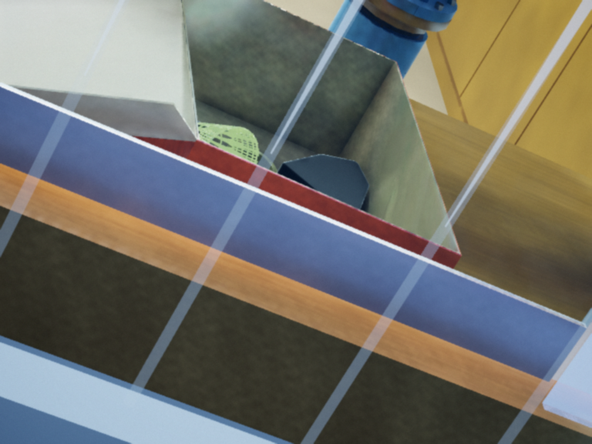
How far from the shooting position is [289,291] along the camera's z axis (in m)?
1.20

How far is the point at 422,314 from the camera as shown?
1.24 meters

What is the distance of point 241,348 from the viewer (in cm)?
118.4

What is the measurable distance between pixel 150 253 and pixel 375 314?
0.18 metres

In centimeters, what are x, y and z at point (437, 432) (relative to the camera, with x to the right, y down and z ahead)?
(9.9, 14.7, 123.1)

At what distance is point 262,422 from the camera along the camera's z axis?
1.22m

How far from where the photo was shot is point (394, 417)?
122.2 centimetres

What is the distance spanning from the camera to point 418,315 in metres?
1.24

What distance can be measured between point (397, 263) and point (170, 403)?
18.3cm

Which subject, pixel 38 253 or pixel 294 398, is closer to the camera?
pixel 38 253

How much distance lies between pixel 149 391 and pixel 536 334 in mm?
280

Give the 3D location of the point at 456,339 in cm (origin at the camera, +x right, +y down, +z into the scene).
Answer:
(11.4, 8.4, 125.5)

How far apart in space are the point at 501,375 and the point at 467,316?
0.163ft

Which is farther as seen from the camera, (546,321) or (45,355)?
(546,321)

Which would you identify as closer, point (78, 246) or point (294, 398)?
point (78, 246)

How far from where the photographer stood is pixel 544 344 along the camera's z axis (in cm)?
126.3

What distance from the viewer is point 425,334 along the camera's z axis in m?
1.25

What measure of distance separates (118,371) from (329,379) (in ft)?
0.47

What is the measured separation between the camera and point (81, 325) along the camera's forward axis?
1.17 meters

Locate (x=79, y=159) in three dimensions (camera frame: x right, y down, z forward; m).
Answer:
(-0.143, -0.041, 1.160)

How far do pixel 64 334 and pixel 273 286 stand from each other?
0.14m
